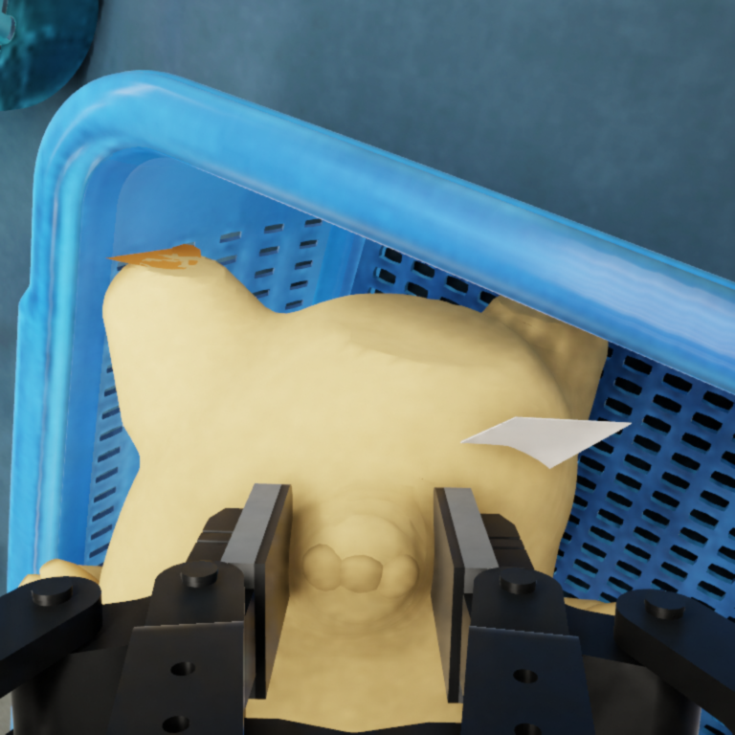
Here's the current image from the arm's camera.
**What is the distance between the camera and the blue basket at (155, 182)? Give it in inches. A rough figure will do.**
About 8 in.

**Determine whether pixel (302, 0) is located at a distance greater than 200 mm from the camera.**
yes

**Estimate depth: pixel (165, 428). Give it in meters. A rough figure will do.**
Depth: 0.19 m.

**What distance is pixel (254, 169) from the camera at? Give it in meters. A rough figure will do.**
It's about 0.16 m away.

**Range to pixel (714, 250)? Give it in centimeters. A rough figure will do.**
Roughly 23 cm.

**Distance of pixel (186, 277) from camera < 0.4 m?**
yes

